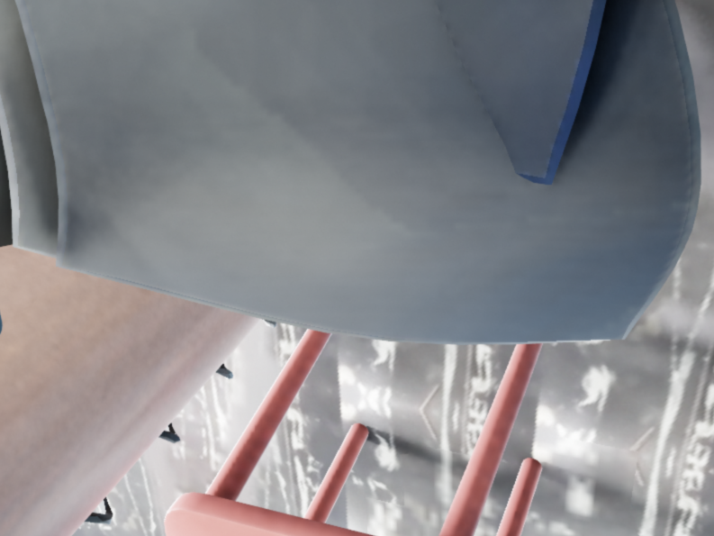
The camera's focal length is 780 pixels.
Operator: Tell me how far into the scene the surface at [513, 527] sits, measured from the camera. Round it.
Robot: Around 1.01 meters.
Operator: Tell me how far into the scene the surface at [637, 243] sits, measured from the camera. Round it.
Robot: Around 0.09 meters.
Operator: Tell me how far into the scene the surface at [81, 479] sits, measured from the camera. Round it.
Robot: Around 0.35 meters.
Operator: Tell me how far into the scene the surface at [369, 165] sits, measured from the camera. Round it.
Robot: Around 0.08 meters.
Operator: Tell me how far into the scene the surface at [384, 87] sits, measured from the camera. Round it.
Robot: Around 0.08 meters.
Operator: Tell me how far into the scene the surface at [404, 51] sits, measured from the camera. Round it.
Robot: Around 0.08 meters.
